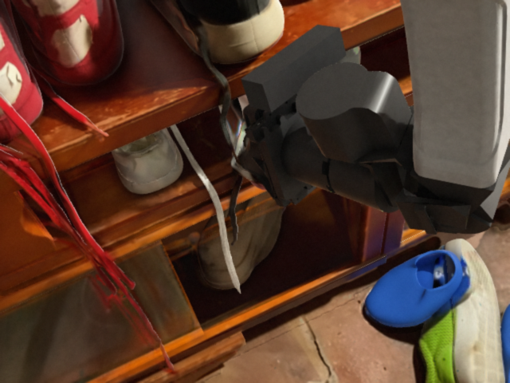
Question: What's the span of the blue slipper located at (410, 281) along its longest direction?
Answer: 16.9 cm.

Question: What gripper opening do I need for the blue slipper located at (410, 281)?
Answer: 9.5 cm.

Question: For this photo, is the red white sneaker located at (13, 103) or the blue slipper located at (410, 281) closer to the camera?
Answer: The red white sneaker.

